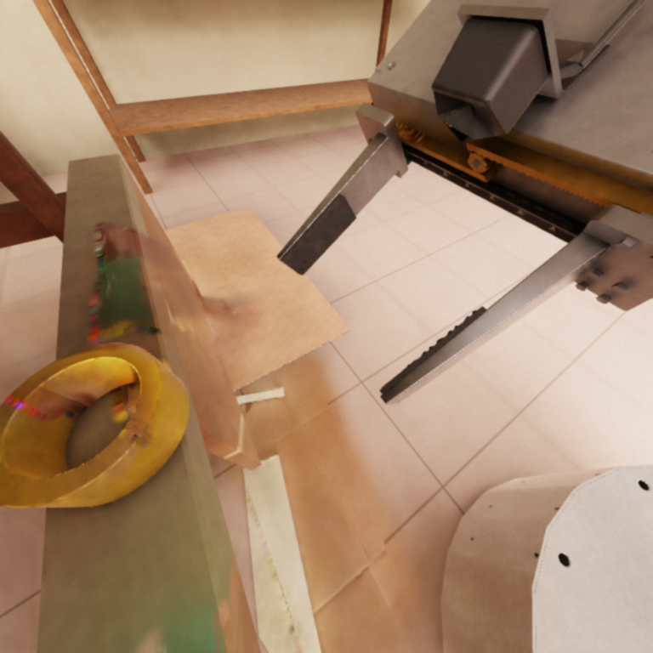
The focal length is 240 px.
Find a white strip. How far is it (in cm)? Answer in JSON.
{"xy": [267, 524], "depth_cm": 50.3}
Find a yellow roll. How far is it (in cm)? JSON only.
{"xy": [138, 457], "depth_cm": 15.4}
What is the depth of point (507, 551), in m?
0.32
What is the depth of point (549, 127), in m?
0.08
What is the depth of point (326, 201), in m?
0.14
